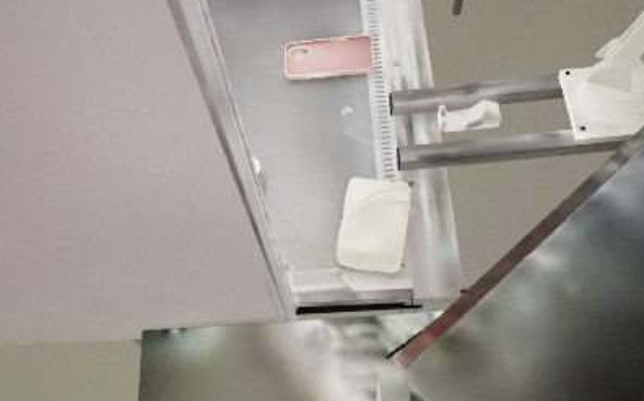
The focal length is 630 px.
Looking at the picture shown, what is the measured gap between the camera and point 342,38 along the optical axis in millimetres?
1217

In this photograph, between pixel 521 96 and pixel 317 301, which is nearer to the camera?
pixel 317 301

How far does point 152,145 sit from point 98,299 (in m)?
0.438

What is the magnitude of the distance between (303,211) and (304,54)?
0.334m

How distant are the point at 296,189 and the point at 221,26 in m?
0.407

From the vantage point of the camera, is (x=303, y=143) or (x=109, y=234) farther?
(x=303, y=143)

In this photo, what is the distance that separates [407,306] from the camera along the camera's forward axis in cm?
102.0

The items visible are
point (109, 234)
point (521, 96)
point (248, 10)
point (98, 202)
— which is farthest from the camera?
point (248, 10)

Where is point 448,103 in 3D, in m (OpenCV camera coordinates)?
(0.211, -0.163, 1.117)

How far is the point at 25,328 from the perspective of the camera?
3.322 ft

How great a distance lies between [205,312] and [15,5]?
25.15 inches

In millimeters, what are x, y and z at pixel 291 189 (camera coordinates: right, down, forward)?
(-52, -19, 1088)

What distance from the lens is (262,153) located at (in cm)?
112.6

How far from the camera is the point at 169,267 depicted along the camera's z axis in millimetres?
791

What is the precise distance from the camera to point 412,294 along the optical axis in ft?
3.235

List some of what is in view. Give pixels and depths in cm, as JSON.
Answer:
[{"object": "pink phone case", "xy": [335, 57], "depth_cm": 120.8}]

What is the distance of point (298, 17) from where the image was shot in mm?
1268

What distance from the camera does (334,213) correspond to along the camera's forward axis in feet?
3.479
